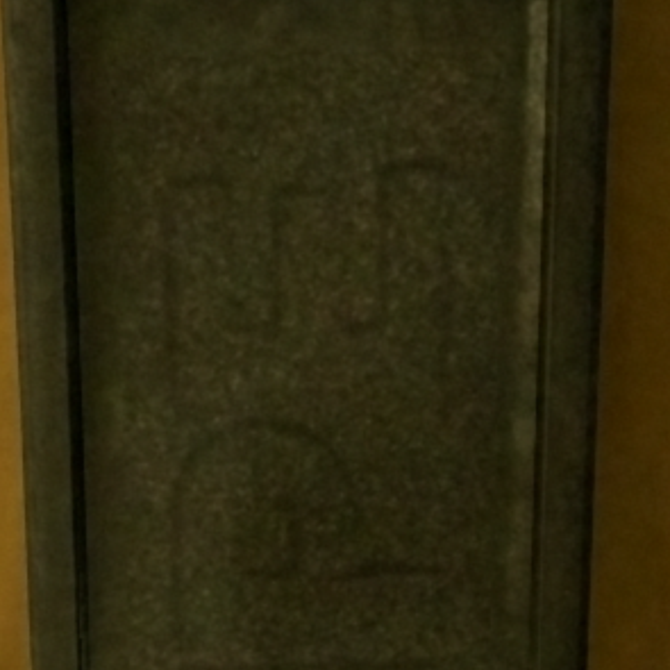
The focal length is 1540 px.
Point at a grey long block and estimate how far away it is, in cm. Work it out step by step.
Position in the image: (409, 455)
Edges: (18, 363), (599, 363)
Size in pixels = 599 - 18 = 581 px
Physical size ≈ 4.9 cm
Distance from the camera = focal length * physical size / size in pixels = 1540 * 4.9 / 581 = 13.0 cm
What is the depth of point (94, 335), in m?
0.13
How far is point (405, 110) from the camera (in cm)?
12.6
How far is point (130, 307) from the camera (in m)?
0.13
